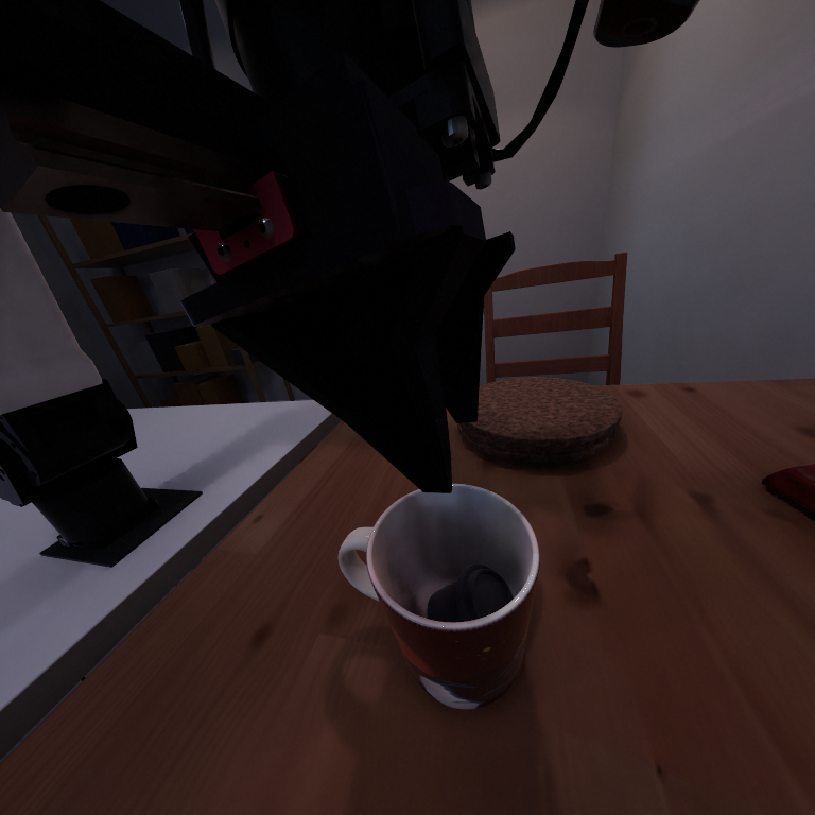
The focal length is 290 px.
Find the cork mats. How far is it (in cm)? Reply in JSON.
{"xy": [545, 458], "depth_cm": 30.3}
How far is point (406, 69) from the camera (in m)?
0.06
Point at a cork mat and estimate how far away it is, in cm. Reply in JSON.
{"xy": [577, 405], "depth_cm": 34.9}
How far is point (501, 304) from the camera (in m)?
1.86
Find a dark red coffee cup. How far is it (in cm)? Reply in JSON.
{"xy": [411, 540], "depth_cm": 18.2}
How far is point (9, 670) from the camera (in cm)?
18.0
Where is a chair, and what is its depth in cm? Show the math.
Location: (545, 276)
Opposite edges: (554, 374), (555, 264)
Size in pixels = sqrt((555 - 554)^2 + (374 - 264)^2) = 110 px
True size ≈ 34.0 cm
Distance = focal length * true size / size in pixels = 290 * 34.0 / 110 = 89.6 cm
